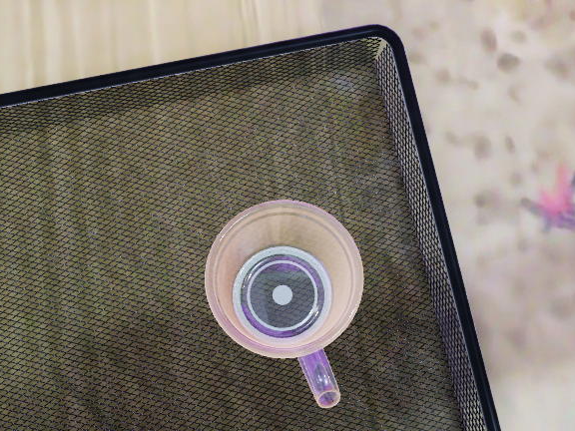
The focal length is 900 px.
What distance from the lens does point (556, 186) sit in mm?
516

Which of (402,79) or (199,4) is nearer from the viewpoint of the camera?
(402,79)

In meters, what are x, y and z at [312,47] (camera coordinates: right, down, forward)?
(0.014, -0.093, 0.495)

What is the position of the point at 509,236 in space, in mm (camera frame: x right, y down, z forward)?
(128, 12, 510)

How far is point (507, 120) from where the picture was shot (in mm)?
523

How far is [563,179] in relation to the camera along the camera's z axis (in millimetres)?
517

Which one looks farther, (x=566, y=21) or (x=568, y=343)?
(x=566, y=21)

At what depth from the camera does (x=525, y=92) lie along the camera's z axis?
52.7 cm

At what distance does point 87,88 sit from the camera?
1.595ft

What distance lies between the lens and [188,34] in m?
0.53

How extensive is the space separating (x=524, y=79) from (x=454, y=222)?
98mm

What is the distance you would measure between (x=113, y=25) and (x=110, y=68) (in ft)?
0.09

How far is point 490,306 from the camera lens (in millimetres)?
502

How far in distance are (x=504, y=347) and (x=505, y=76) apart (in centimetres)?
16.0

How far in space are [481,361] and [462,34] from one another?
19.8 cm

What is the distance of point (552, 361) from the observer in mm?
497

